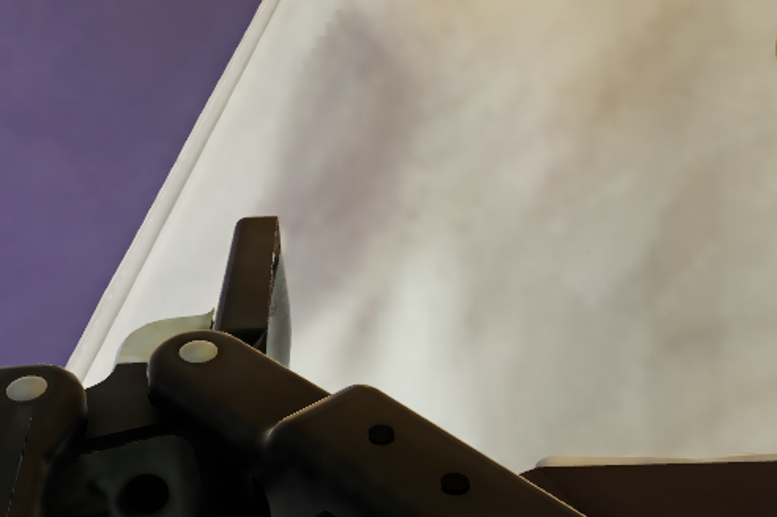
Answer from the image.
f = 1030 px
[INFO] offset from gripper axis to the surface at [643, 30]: 9cm to the right and 3cm down.
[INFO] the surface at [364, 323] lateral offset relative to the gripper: 2cm to the left.
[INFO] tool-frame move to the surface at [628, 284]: 6cm to the right, 8cm down and 14cm forward.
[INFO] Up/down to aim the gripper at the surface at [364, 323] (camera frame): Down.
